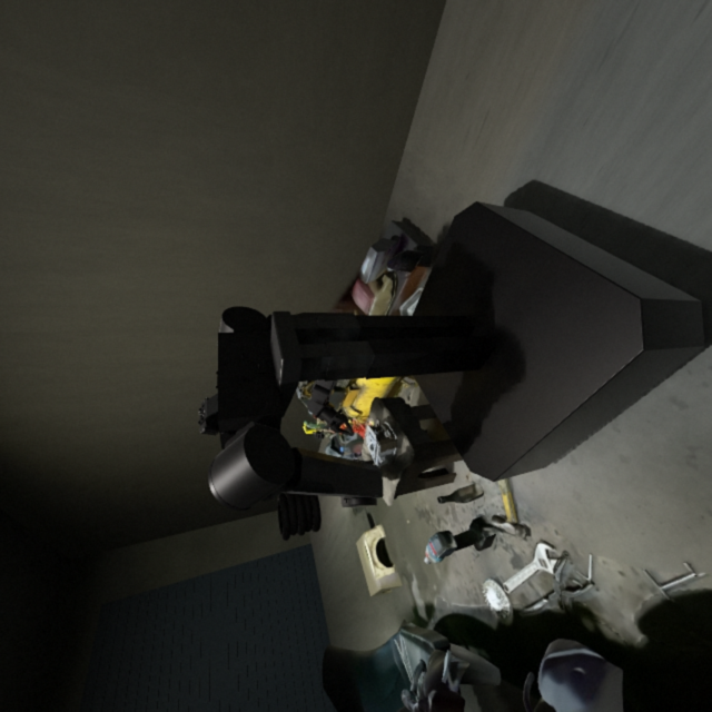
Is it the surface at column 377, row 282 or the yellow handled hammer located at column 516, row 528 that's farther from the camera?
Farther: the surface at column 377, row 282
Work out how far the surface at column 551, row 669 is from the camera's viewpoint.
Approximately 523 mm.
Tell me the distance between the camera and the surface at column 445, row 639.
It's 880 mm away.
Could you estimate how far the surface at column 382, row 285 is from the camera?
Roughly 1502 mm from the viewpoint.
